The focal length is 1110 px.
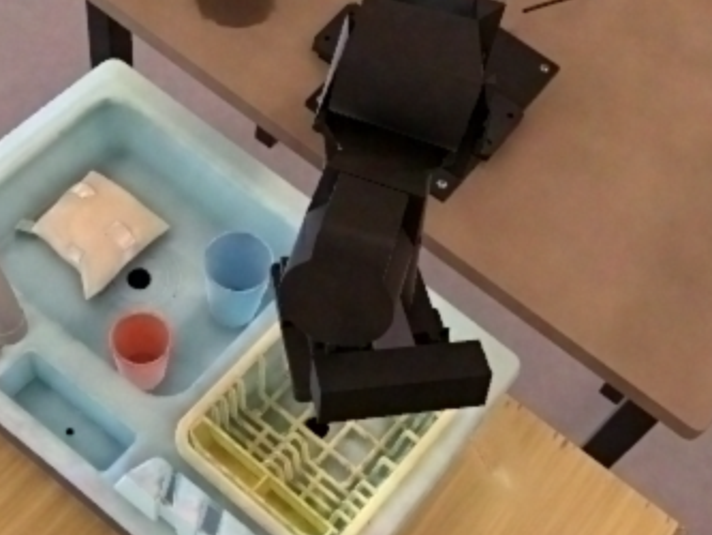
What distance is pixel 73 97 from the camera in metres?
0.828

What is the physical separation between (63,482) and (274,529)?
6.16 inches

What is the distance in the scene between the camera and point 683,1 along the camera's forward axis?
1162 millimetres

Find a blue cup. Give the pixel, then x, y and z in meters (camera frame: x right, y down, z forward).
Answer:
(229, 260), at (-0.091, -0.005, 0.805)

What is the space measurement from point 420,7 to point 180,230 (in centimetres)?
37.6

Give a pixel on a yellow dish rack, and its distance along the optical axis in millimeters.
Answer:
(242,488), 699 millimeters

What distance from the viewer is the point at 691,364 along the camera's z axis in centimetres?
94.4

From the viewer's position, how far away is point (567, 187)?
1.018 meters

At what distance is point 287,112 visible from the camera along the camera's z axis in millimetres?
1010

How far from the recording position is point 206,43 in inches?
40.72

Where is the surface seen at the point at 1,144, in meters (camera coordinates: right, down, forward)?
(-0.253, -0.087, 0.798)

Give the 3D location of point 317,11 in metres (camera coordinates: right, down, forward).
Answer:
(-0.037, -0.244, 1.075)

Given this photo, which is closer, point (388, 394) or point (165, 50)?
point (388, 394)

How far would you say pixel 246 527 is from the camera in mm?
677

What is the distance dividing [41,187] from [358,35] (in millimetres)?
388

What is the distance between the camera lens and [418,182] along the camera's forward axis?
0.538 m

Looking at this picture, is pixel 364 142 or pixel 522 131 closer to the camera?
pixel 364 142

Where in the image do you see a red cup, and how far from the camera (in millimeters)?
(133, 341), 780 millimeters

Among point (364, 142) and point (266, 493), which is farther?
point (266, 493)

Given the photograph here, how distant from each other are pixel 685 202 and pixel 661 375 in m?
0.186
